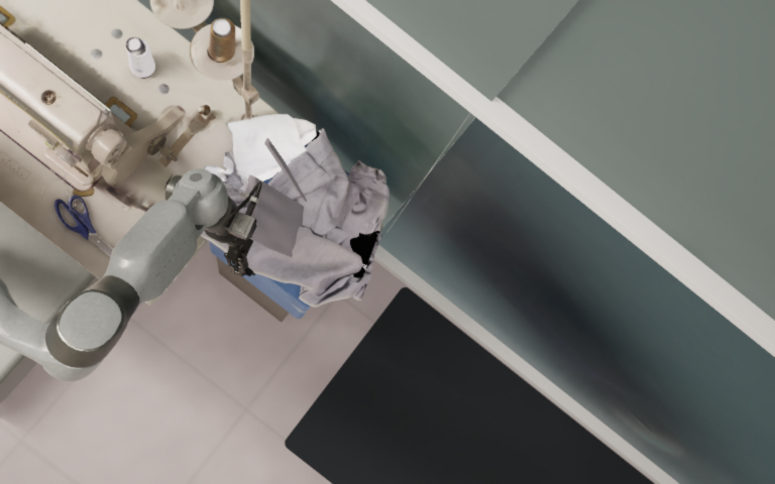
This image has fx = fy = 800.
Tell me the distance from the viewpoint to the white cylinder near (x=141, y=65). Round it. Don't use digits.
=> one hundred seventy centimetres
Do you know how wide the cream sewing machine near (x=101, y=142) is? Round it. Don't use digits.
=> seven centimetres
Give me the range from the camera to the brown thread cone near (x=217, y=48). Round it. Don't use digits.
=> one hundred fifty-five centimetres
